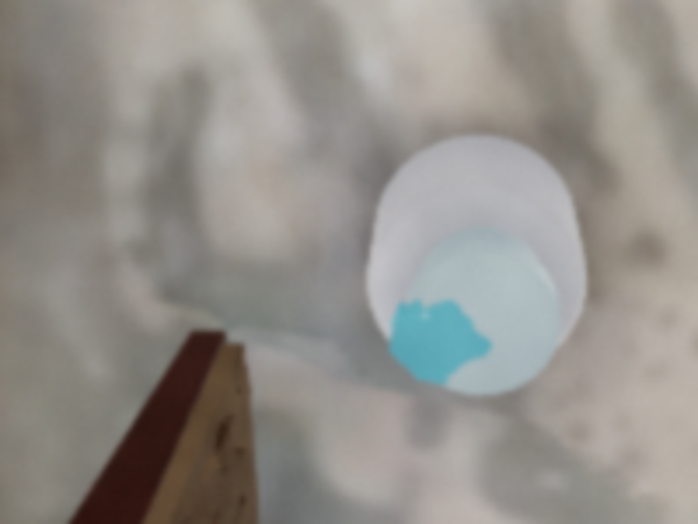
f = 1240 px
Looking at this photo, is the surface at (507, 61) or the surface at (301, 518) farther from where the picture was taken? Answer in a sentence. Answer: In terms of distance to the camera, between the surface at (507, 61) and the surface at (301, 518) the larger belongs to the surface at (301, 518).
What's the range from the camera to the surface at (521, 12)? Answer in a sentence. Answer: In camera coordinates, the surface at (521, 12) has a depth of 17.6 centimeters.
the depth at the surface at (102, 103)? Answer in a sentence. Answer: The z-distance from the camera to the surface at (102, 103) is 18.2 centimeters.
